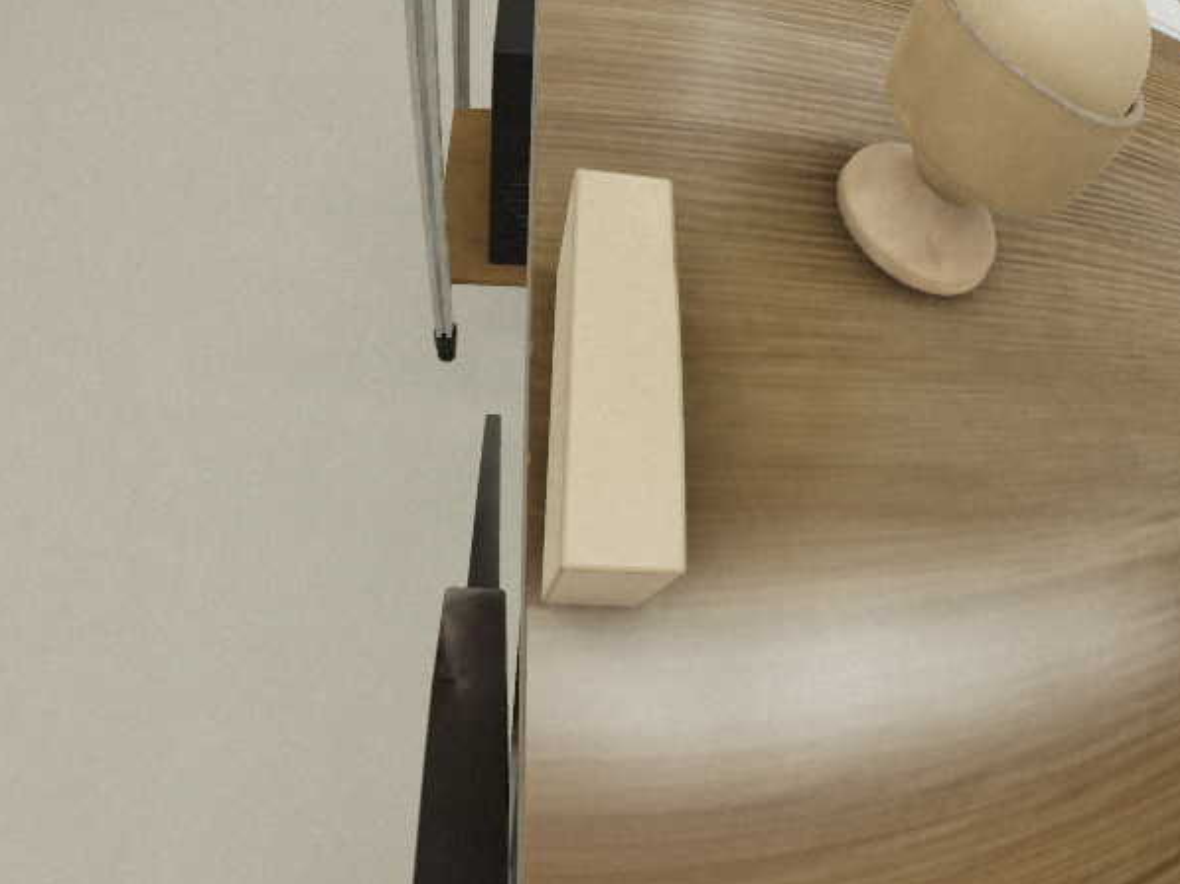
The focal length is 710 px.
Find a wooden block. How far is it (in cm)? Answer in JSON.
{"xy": [636, 395], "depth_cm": 9.0}
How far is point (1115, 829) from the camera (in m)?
0.084
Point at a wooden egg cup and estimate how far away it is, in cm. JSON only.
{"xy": [1017, 139], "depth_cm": 9.5}
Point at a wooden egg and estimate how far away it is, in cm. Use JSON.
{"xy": [1090, 60], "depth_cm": 8.1}
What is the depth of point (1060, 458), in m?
0.122
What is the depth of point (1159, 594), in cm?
10.7
